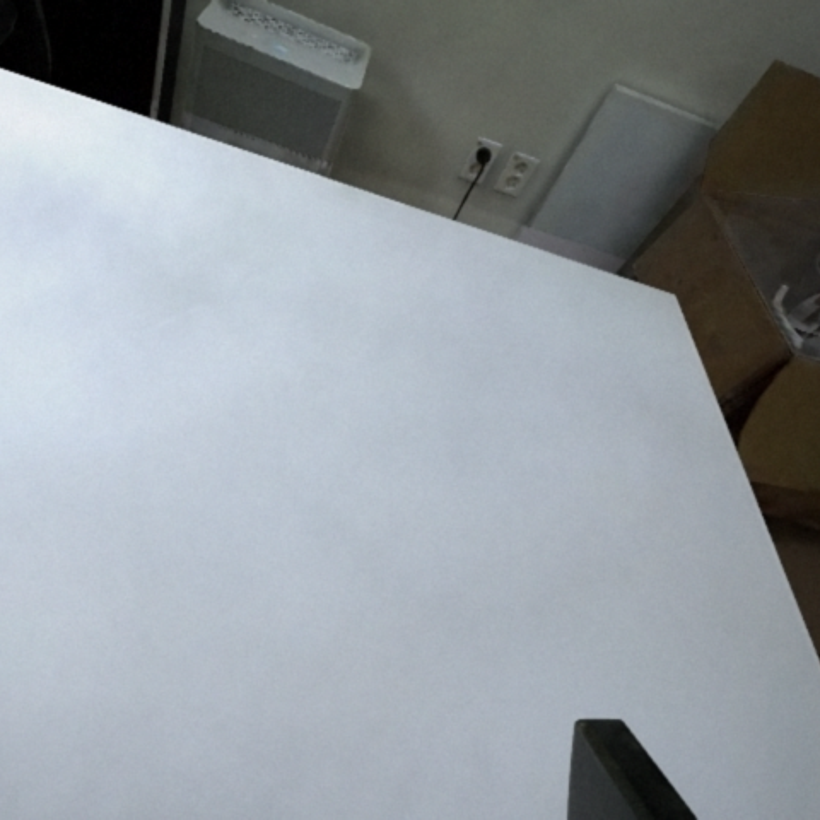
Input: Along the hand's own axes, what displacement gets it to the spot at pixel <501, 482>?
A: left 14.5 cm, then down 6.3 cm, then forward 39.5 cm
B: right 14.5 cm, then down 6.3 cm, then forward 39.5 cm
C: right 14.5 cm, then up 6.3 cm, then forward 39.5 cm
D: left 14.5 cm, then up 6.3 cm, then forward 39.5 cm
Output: B: right 14.5 cm, then down 6.3 cm, then forward 39.5 cm
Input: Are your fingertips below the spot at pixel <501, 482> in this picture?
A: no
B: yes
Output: B: yes
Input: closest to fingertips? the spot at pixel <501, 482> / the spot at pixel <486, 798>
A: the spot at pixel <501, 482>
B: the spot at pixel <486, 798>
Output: B: the spot at pixel <486, 798>
